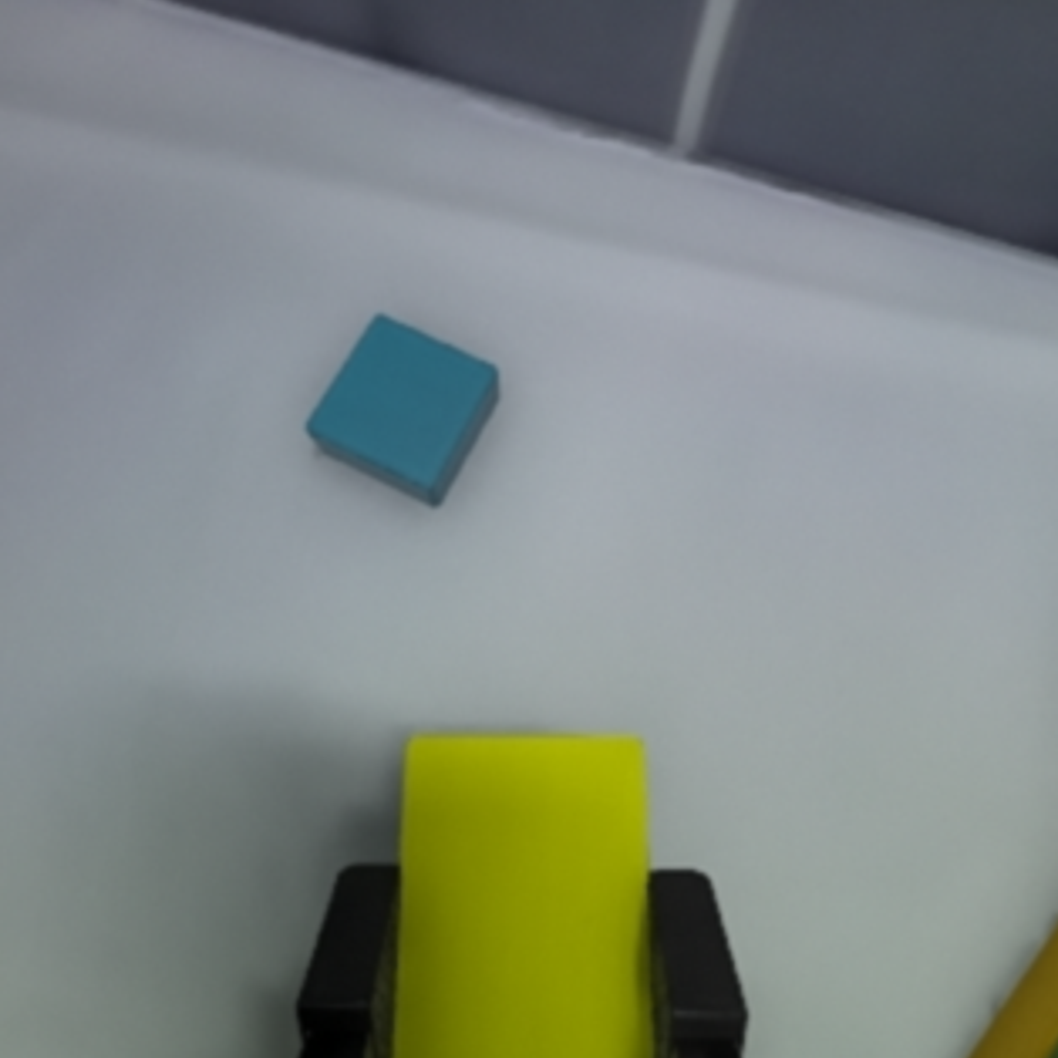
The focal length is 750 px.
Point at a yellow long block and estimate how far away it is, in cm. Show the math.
Location: (507, 961)
Endpoints: (401, 913), (646, 913)
Size in pixels = 646 - 401 = 245 px
True size ≈ 2.9 cm
Distance from the camera = focal length × true size / size in pixels = 750 × 2.9 / 245 = 8.9 cm
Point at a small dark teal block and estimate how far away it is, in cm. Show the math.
Location: (402, 439)
Endpoints: (370, 476), (438, 340)
Size in pixels = √((438 - 370)² + (476 - 340)²) = 152 px
True size ≈ 3.2 cm
Distance from the camera = focal length × true size / size in pixels = 750 × 3.2 / 152 = 15.8 cm
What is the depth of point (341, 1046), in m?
0.07
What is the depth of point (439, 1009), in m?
0.09
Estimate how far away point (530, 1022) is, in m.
0.09
